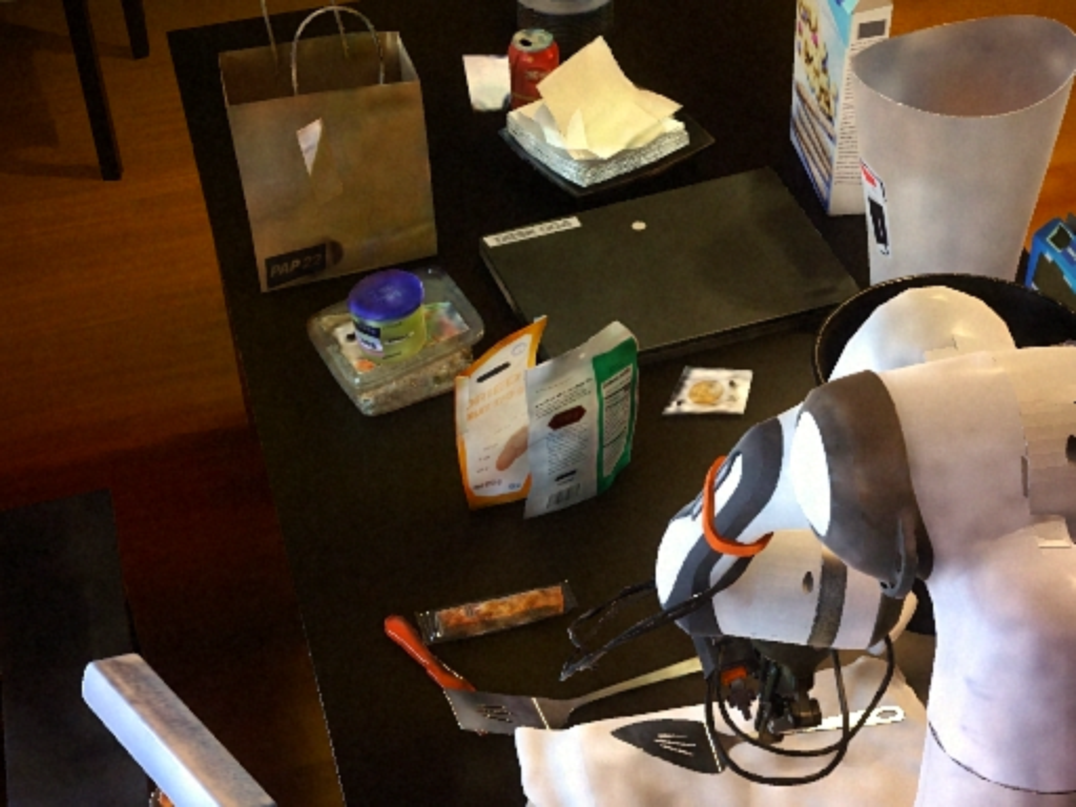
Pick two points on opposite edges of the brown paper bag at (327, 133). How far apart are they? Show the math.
Real size ~ 21.9 cm
Edge pixels: (235, 151), (424, 115)
Size in the image = sqrt((424 - 235)**2 + (151 - 115)**2) = 192 px
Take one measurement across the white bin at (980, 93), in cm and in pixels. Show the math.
Real size ~ 20.7 cm
Edge pixels: (859, 152), (1054, 146)
Size in the image = sqrt((1054 - 859)**2 + (152 - 146)**2) = 195 px
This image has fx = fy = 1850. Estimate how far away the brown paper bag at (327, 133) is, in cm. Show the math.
Distance from the camera = focal length * real size / size in the image = 1850 * 21.9 / 192 = 211.0 cm
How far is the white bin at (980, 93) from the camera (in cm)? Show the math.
Distance from the camera = focal length * real size / size in the image = 1850 * 20.7 / 195 = 196.4 cm
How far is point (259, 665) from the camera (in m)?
2.79
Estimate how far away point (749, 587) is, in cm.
133.3
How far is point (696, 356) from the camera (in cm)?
212.0
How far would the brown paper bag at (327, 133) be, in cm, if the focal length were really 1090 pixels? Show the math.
Distance from the camera = focal length * real size / size in the image = 1090 * 21.9 / 192 = 124.3 cm
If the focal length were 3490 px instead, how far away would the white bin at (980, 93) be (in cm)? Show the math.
Distance from the camera = focal length * real size / size in the image = 3490 * 20.7 / 195 = 370.5 cm
